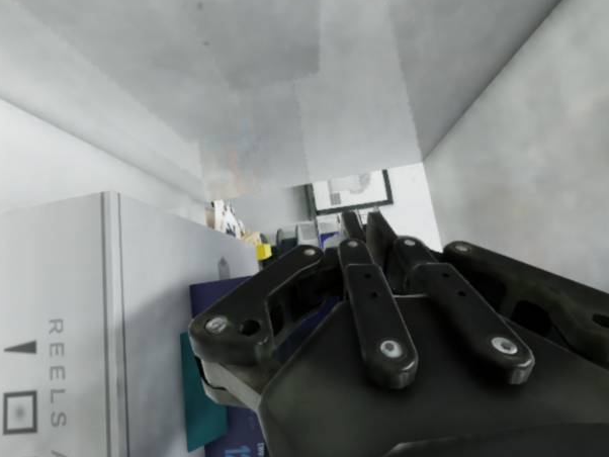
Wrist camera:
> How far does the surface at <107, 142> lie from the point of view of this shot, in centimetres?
Approximately 19.6 cm.
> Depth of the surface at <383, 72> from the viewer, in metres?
I'd say 0.170 m.
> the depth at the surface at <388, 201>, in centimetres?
113.6 cm.
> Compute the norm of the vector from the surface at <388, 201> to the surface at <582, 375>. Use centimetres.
Estimated: 111.9 cm.
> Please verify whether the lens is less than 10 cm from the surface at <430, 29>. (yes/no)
No
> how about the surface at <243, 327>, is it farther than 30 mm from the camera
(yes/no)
Yes
